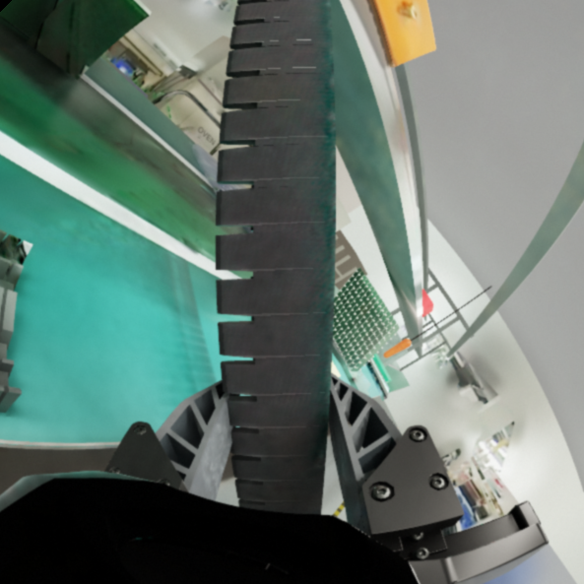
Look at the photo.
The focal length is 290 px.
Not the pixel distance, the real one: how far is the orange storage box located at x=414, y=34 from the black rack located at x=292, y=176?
around 46 cm
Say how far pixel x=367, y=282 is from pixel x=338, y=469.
around 112 cm
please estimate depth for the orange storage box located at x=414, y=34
around 29 cm
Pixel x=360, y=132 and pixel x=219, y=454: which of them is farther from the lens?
pixel x=360, y=132
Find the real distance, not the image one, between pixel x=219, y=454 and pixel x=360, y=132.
around 70 cm
